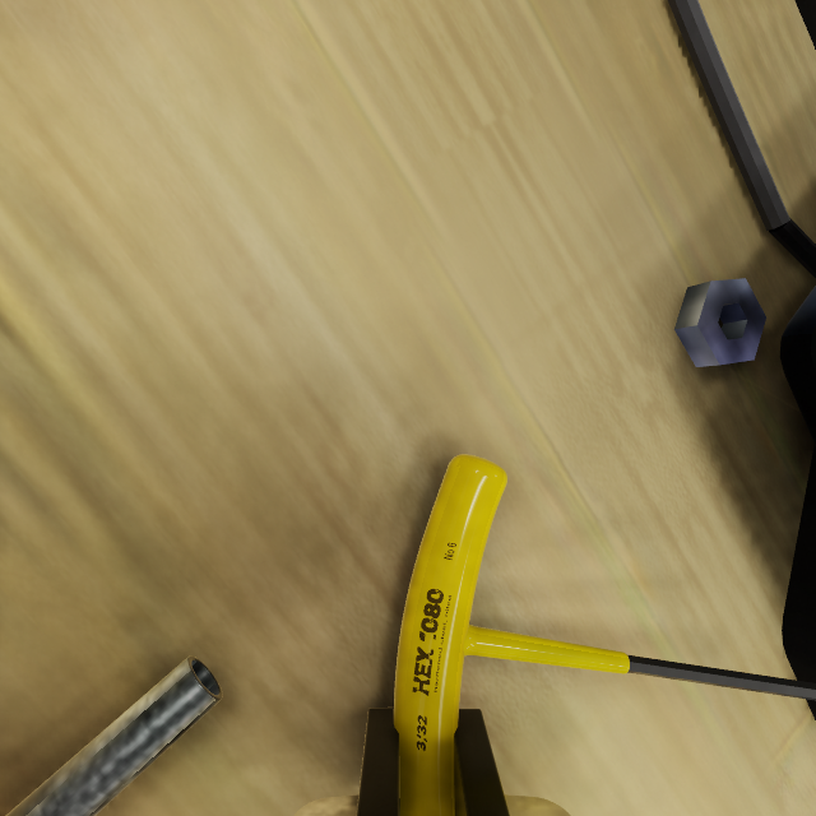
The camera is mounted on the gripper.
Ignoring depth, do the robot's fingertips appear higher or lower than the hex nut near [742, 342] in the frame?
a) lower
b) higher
a
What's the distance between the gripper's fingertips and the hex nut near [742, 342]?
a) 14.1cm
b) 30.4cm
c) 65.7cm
a
